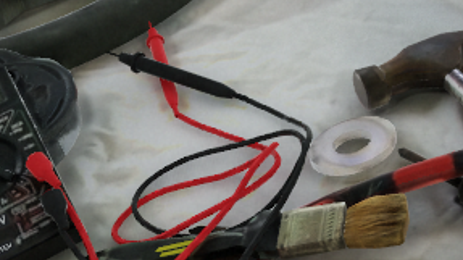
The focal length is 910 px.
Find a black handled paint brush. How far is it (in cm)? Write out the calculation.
Pixel: (371, 218)
Edge pixels: (263, 236), (409, 218)
Apparent size = √((409 − 263)² + (236 − 218)²) = 147 px
Real size ≈ 7.4 cm
Depth = focal length × real size ÷ apparent size = 910 × 7.4 ÷ 147 = 45.8 cm
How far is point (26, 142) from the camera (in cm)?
52.8
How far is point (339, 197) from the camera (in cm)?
47.2
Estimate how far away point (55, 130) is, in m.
0.55
